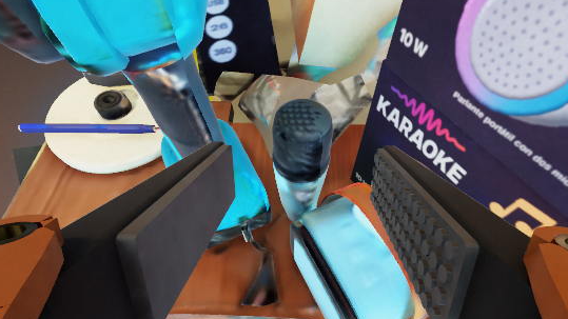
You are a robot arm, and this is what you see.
in gripper-cam coordinates, is the light blue microphone at x=295, y=183 an up move or a down move?
=> Move down in the image.
in gripper-cam coordinates, is the spot at x=477, y=179 an up move or a down move?
=> Move down in the image.
Tell the distance of the fingers tips to the blue pen at x=80, y=127.
=> Looks like 29.1 cm.
How far is the spot at x=286, y=121 displaced vertically from the end effector's aim, in the end effector frame?
=> A correction of 0.9 cm up.
Camera view: the spot at x=477, y=179 left or right of the gripper?
=> Right, that's it.
Should the TCP slide left or right to align with the spot at x=435, y=140?
=> Right, that's it.
